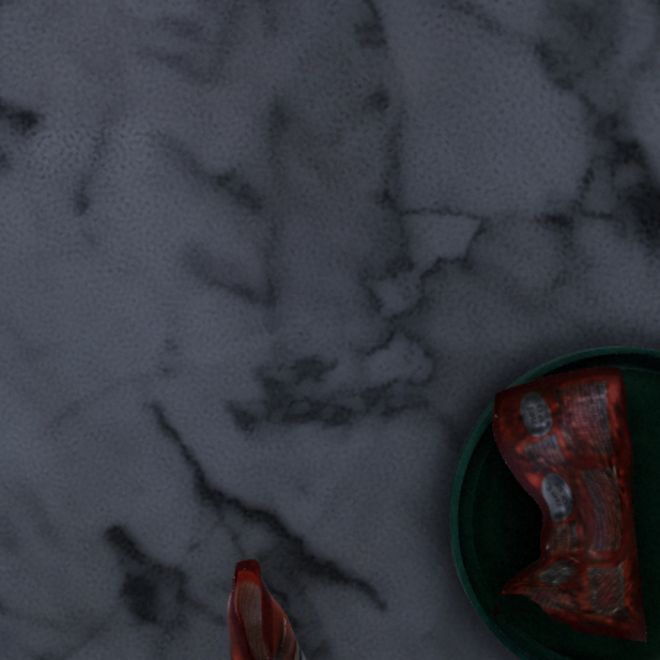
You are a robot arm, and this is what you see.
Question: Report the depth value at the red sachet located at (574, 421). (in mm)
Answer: 236 mm.

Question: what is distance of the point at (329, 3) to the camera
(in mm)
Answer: 238 mm.

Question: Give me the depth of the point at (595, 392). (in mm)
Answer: 239 mm.

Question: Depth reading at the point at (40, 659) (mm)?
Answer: 238 mm.

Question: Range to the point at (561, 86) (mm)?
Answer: 243 mm.

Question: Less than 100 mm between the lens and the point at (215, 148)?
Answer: No.

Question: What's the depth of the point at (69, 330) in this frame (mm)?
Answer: 236 mm.

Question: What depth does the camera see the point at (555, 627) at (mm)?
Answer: 242 mm.

